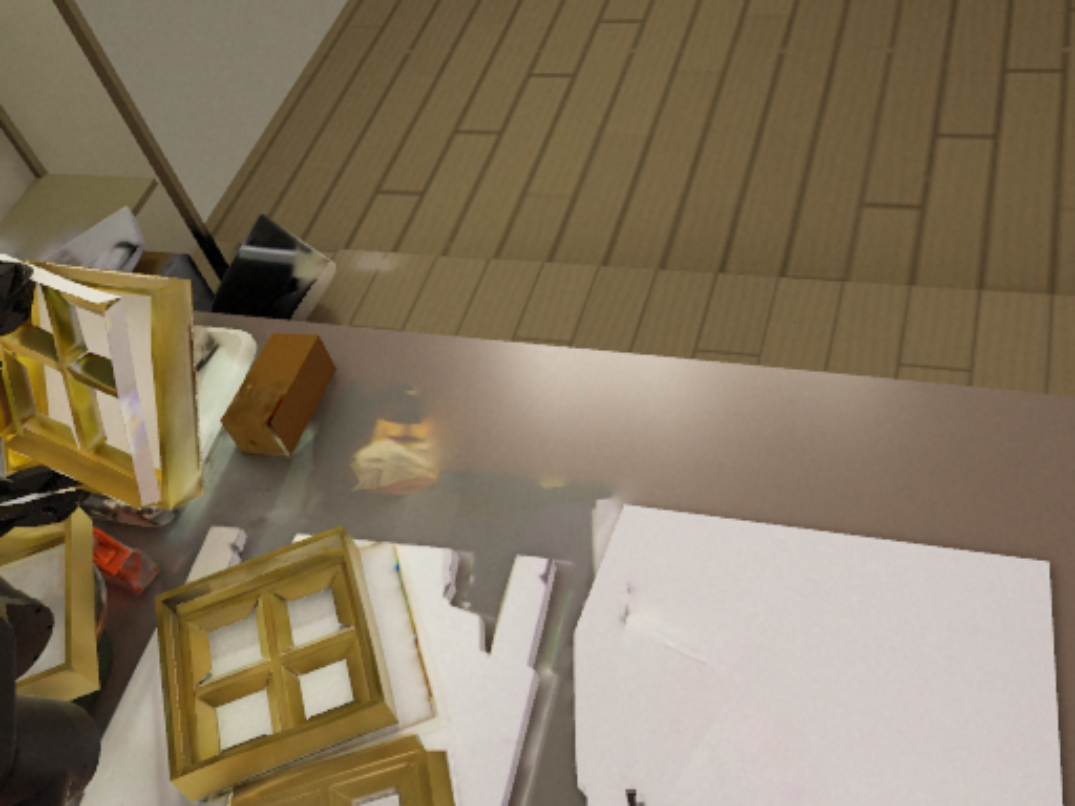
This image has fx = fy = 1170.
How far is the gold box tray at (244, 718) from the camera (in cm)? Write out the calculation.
True size ~ 26.8 cm
Edge pixels: (163, 702), (375, 621)
Size in the image = sqrt((375 - 163)**2 + (702 - 621)**2) = 227 px
Distance from the camera = focal length * true size / size in the image = 1170 * 26.8 / 227 = 138.1 cm
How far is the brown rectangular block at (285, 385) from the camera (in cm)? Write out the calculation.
True size ~ 20.4 cm
Edge pixels: (246, 453), (316, 333)
Size in the image = sqrt((316 - 246)**2 + (453 - 333)**2) = 139 px
Distance from the camera = focal length * true size / size in the image = 1170 * 20.4 / 139 = 171.7 cm
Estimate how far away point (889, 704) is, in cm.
128.0
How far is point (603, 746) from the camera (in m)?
1.32
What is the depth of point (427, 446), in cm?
166.5
